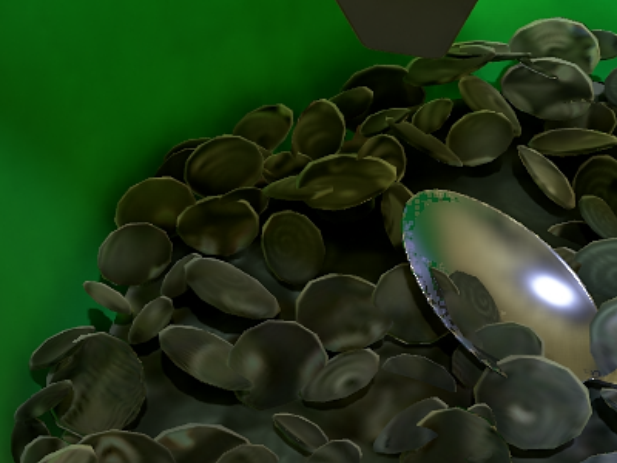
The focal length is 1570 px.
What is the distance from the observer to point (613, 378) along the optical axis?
362 mm

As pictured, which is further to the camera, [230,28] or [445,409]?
[230,28]

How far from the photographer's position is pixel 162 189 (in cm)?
40.5

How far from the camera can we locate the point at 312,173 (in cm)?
40.4

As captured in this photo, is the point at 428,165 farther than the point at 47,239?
Yes

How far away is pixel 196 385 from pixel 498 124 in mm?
110

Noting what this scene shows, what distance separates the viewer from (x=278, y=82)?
1.480 ft

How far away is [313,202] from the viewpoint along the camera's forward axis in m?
0.394

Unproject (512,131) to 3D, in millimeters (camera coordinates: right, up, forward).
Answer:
(54, 26, 412)

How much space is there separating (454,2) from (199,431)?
0.144 metres

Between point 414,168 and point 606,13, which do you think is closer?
point 414,168

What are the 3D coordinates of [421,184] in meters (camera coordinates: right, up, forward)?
(0.030, 0.012, 0.418)

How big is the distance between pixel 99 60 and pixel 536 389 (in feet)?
0.446

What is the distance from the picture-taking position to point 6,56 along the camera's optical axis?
36.0 centimetres

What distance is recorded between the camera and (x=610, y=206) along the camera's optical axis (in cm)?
40.7

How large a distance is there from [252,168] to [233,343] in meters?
0.058

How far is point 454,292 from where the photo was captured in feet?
1.200
